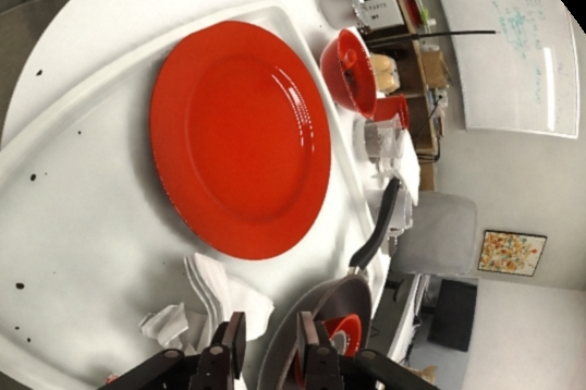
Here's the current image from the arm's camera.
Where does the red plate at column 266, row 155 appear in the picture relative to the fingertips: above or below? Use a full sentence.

In the picture, the red plate at column 266, row 155 is above the fingertips.

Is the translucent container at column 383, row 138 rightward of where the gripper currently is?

Yes.

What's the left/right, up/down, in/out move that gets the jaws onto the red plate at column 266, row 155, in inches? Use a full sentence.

The move that takes the tool tip to the red plate at column 266, row 155, in its own frame, is 0 in to the left, 5 in up and 6 in forward.

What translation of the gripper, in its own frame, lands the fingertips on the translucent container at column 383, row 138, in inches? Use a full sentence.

In the end effector's own frame, reaching the translucent container at column 383, row 138 takes a move of 8 in to the right, 7 in up and 12 in forward.

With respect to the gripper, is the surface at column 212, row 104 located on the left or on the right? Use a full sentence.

The lateral correction needed for the surface at column 212, row 104 is to the left.

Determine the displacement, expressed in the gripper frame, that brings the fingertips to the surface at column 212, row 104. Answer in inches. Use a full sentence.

The hand-frame displacement from the fingertips to the surface at column 212, row 104 is 2 in to the left, 6 in up and 4 in forward.

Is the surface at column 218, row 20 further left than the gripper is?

Yes.

